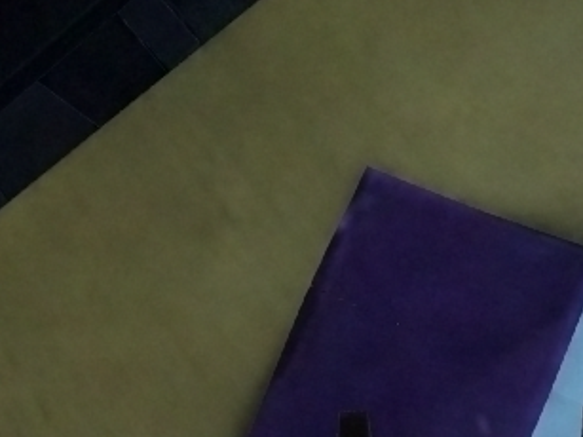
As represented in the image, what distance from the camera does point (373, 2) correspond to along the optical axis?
0.982 feet

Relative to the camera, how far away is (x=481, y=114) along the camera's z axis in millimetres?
283

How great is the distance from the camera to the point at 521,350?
251 millimetres

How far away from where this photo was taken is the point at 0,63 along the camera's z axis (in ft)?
1.050

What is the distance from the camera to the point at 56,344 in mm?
291

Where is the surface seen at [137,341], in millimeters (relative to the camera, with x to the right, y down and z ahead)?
(-65, 53, 286)

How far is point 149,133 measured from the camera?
303 millimetres

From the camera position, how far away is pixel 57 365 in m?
0.289

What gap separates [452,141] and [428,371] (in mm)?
95

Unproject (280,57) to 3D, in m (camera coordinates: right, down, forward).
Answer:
(-0.005, -0.069, 0.301)

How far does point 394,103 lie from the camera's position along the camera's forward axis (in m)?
0.289

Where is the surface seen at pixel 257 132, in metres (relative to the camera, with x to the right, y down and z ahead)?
(-0.015, -0.037, 0.296)

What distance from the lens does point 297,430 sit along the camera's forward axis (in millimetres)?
263
